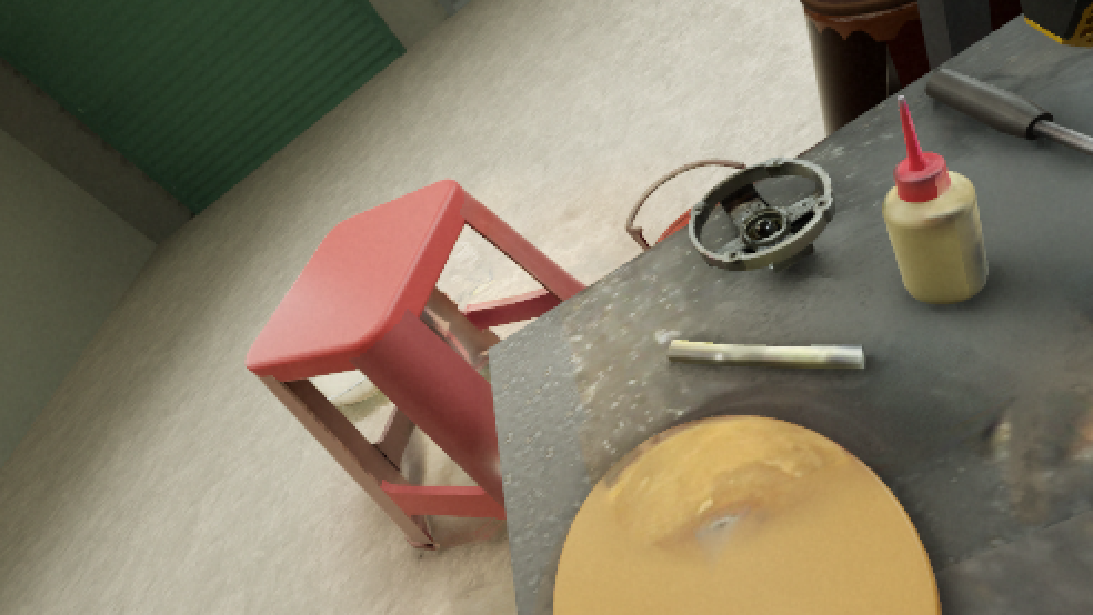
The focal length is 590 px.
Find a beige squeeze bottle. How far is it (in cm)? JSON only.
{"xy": [949, 240], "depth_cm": 31.3}
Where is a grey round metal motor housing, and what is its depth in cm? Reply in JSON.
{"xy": [776, 251], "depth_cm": 41.1}
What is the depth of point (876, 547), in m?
0.281
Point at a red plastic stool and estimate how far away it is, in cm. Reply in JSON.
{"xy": [363, 303], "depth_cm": 75.7}
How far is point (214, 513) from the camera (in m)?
1.607
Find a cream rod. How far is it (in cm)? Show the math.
Position in the image: (689, 351)
Opposite edges: (666, 352), (866, 357)
Apparent size = sqrt((866 - 666)^2 + (357 - 352)^2) = 200 px
Real size ≈ 13.0 cm
Depth = focal length * real size / apparent size = 590 * 13.0 / 200 = 38.4 cm
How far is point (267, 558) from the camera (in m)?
1.347
